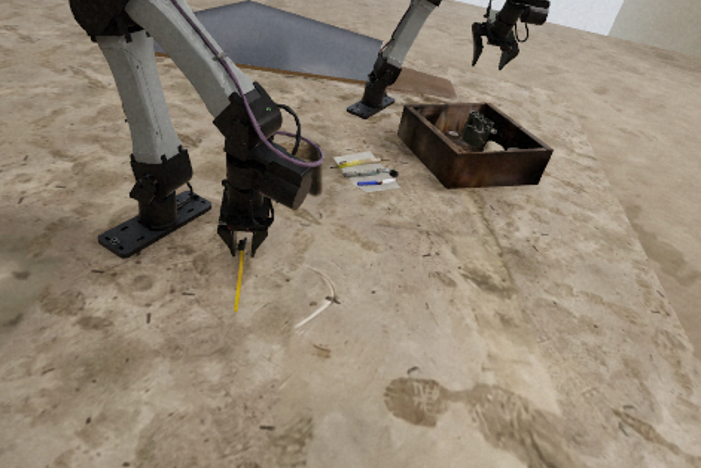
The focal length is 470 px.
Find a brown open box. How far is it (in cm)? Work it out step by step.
Pixel: (490, 172)
Endpoints: (407, 146), (550, 146)
Apparent size = 550 − 407 = 143 px
Physical size ≈ 36.1 cm
Depth = focal length × physical size / apparent size = 470 × 36.1 / 143 = 118.7 cm
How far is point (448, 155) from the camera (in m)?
1.123
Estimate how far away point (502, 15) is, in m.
1.349
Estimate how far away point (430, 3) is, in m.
1.277
